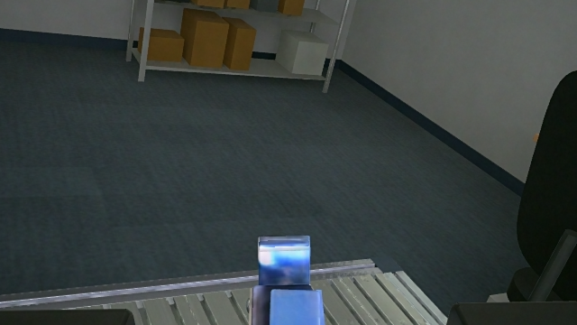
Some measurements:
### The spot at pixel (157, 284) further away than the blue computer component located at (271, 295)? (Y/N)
Y

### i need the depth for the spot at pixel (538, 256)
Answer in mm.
1573 mm

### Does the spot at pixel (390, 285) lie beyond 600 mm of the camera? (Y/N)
Y

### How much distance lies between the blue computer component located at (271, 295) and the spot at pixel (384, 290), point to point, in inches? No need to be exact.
30 in

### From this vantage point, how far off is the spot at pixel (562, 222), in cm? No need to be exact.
148 cm

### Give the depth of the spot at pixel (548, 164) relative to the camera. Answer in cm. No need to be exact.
151 cm

